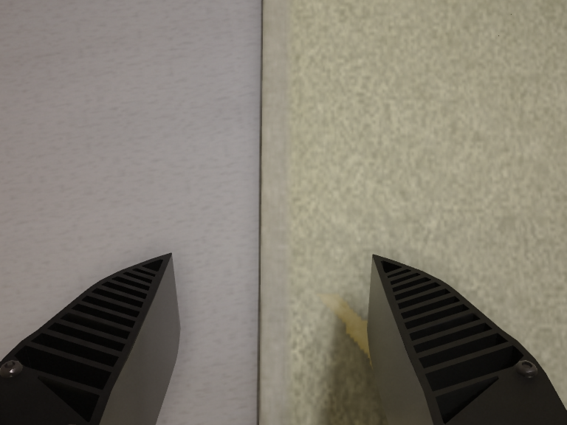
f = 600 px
Distance from the fingertips to the point at x=123, y=258: 1.8 in.
Compared with the fingertips, the point at x=52, y=235 sits off to the side by 2.5 in left.
Aligning the TCP with the point at x=484, y=221 requires a shift to the right.
In this camera frame, the fingers aim at the point at x=484, y=221 once they move up.
